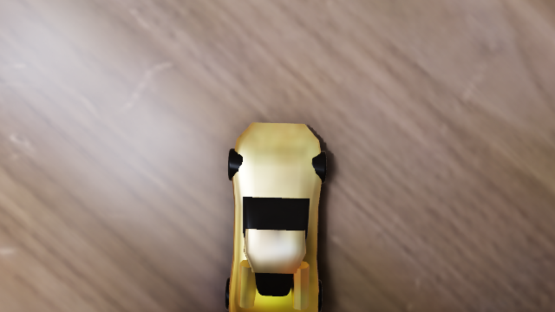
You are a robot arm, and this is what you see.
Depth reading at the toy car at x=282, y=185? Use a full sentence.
The toy car at x=282, y=185 has a depth from the camera of 0.161 m.
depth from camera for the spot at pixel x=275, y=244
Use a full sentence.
As far as I can tell, the spot at pixel x=275, y=244 is 0.155 m from the camera.
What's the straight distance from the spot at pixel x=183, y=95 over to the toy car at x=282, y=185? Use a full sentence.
Taking depth into account, the spot at pixel x=183, y=95 and the toy car at x=282, y=185 are 0.042 m apart.
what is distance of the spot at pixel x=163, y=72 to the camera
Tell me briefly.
The depth of the spot at pixel x=163, y=72 is 0.169 m.
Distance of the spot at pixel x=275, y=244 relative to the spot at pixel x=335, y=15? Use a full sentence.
The vector from the spot at pixel x=335, y=15 to the spot at pixel x=275, y=244 has a length of 0.072 m.
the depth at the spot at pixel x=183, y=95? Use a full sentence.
The distance between the lens and the spot at pixel x=183, y=95 is 0.170 m.
